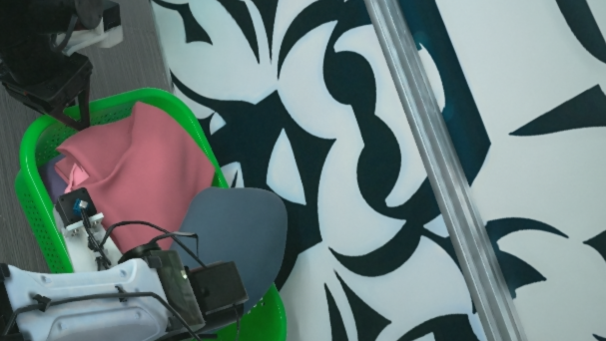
How far from the camera would you say the spot at [129, 281] is, in centimetres? -> 69.5 centimetres
The spot at [173, 167] is how far from the spot at [11, 180], in centimetres? -> 23.9 centimetres
The spot at [108, 194] to the spot at [32, 153], how far, in centimetres? -> 9.5 centimetres
